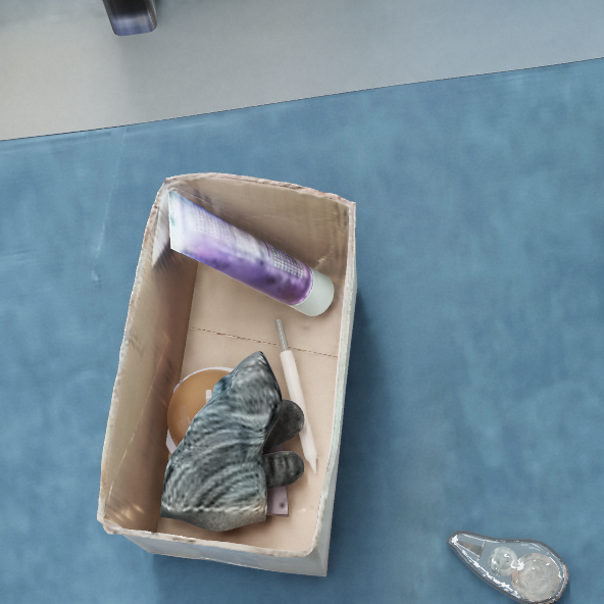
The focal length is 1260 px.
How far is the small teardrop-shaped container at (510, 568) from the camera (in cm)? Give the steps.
True size ≈ 7.2 cm
Edge pixels: (465, 563), (568, 576)
Size in the image = √((568 - 465)² + (576 - 563)²) = 104 px
Distance = focal length · true size / size in the image = 1260 · 7.2 / 104 = 87.2 cm
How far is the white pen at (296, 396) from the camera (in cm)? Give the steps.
True size ≈ 11.8 cm
Edge pixels: (277, 319), (315, 473)
Size in the image = √((315 - 277)² + (473 - 319)²) = 159 px
Distance = focal length · true size / size in the image = 1260 · 11.8 / 159 = 93.5 cm
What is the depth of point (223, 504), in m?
0.87
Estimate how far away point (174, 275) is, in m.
0.89
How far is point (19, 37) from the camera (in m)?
1.88
